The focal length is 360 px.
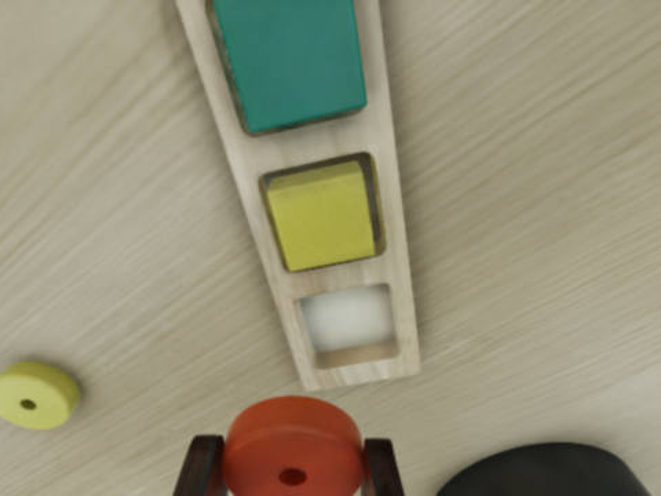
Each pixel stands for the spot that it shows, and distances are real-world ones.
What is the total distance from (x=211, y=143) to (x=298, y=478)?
10.8 cm

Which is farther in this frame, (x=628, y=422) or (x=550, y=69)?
(x=628, y=422)

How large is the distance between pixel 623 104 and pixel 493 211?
0.053 meters

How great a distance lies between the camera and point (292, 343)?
0.488ft

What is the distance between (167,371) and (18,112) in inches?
4.84

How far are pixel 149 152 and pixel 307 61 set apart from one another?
0.229 feet

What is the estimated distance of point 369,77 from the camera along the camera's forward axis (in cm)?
10.6

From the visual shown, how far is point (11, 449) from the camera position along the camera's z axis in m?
0.191

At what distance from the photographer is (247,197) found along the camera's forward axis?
0.120 meters

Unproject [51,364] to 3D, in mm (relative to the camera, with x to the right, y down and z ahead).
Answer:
(-135, 56, 165)

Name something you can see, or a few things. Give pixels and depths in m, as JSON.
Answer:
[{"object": "yellow block", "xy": [332, 211], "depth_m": 0.118}, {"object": "yellow disc", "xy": [30, 389], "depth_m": 0.157}]

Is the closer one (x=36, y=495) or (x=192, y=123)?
(x=192, y=123)

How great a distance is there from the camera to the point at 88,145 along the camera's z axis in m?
0.122

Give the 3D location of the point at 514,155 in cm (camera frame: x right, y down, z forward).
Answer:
(6.7, -3.4, 13.3)

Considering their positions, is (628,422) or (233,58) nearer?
(233,58)

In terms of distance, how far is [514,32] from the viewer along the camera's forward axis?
11.6 centimetres

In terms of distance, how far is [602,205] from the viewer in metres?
0.144

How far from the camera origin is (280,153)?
4.48 inches
